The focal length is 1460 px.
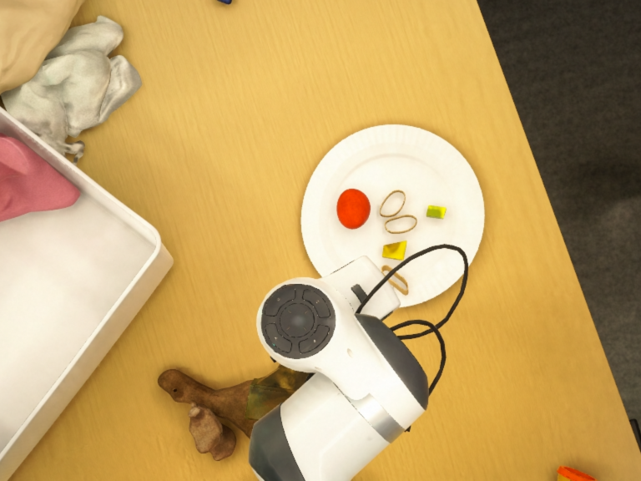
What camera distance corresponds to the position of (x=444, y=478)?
1.761 metres

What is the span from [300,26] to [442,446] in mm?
557

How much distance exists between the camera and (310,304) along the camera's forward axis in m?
1.305

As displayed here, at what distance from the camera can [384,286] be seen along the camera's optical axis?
1.453m

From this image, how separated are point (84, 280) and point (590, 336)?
62.9cm

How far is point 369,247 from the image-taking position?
180.7 centimetres

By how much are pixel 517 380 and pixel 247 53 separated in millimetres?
533

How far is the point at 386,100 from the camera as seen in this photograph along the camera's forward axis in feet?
6.019

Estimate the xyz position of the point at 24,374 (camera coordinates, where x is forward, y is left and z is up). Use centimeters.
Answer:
(181.0, 36.8, -16.6)

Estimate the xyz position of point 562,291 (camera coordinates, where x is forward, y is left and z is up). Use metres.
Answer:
(1.786, -0.297, -0.063)

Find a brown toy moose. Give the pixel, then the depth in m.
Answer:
[209, 438], 1.743 m

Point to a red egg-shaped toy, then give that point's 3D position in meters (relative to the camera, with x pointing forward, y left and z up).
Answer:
(349,216), at (1.771, -0.035, 0.029)

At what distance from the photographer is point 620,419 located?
1759 millimetres

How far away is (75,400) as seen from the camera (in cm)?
180.3

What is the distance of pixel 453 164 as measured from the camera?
180.1 centimetres

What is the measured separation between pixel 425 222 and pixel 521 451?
0.302 meters
